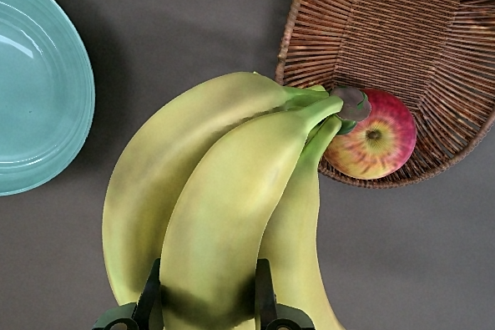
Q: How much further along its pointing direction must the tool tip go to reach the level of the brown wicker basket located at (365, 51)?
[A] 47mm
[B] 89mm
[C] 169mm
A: C
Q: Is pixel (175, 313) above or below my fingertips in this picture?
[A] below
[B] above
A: A
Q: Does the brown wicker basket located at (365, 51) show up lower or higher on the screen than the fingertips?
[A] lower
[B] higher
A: B
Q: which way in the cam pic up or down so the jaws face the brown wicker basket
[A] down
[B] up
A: B
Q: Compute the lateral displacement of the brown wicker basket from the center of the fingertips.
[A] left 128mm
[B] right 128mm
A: B
